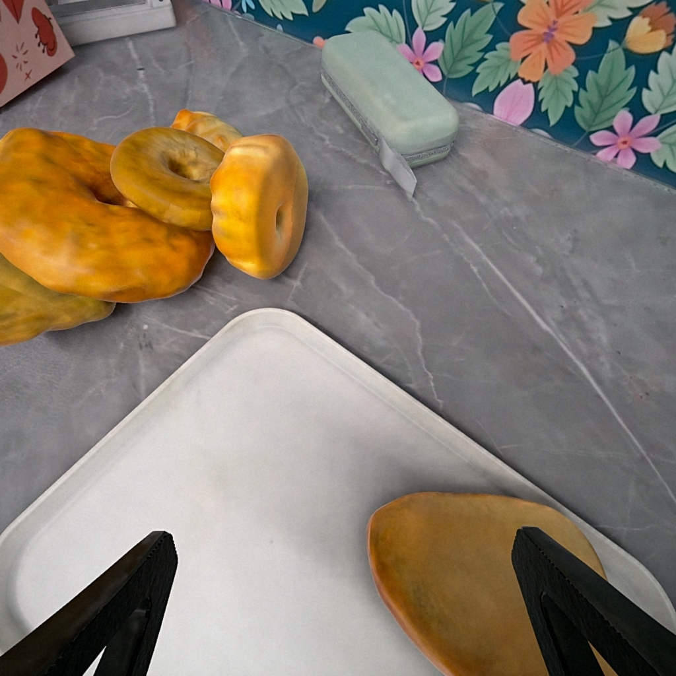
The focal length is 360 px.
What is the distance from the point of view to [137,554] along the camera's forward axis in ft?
0.272

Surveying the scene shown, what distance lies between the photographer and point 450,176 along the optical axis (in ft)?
1.143

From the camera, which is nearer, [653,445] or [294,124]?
[653,445]

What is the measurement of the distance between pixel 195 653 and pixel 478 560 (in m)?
0.144

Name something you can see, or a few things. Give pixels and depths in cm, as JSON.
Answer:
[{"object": "golden fake bread", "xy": [268, 206], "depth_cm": 22.4}, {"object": "green case", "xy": [365, 82], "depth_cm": 33.4}]

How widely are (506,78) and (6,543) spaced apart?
0.569 metres

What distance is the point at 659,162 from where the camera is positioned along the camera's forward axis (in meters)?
0.384

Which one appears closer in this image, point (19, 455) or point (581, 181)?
point (19, 455)

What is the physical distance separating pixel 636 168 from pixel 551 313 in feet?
0.851

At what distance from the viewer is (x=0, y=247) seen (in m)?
0.198

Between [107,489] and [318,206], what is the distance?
0.258 meters

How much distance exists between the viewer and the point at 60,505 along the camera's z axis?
19.5cm

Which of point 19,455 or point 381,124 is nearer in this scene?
point 19,455

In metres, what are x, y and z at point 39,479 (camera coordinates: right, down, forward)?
(-0.171, 0.081, 0.206)

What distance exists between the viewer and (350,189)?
1.084 ft

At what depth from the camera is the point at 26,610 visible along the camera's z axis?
0.578 feet

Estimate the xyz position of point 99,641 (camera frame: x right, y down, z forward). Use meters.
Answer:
(-0.044, 0.056, 0.066)

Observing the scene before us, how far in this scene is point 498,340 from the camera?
0.882 feet
